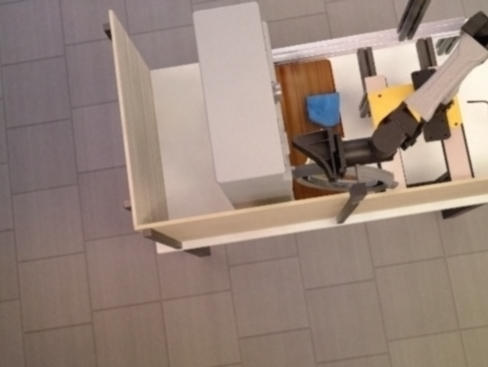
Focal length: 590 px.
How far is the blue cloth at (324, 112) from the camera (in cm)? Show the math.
Physical span ≈ 9.7 cm
Edges: (322, 94), (326, 127)
Span in pixels = √((326 − 322)² + (127 − 94)²) = 33 px
Distance = focal length × physical span / span in pixels = 590 × 9.7 / 33 = 173.4 cm
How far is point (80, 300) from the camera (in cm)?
253.9
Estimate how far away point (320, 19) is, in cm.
269.3
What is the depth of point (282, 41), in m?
2.685
